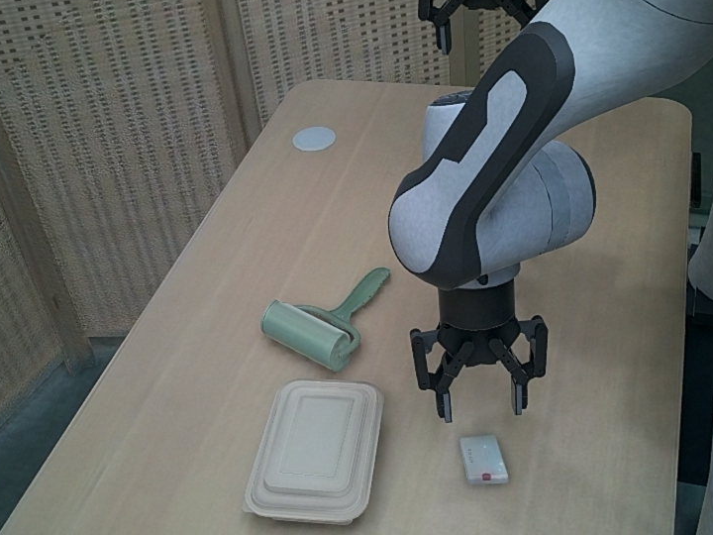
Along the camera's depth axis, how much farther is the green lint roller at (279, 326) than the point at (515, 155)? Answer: around 52 centimeters
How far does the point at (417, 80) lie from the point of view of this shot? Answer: around 198 centimeters
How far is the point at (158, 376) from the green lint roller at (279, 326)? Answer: around 17 centimeters
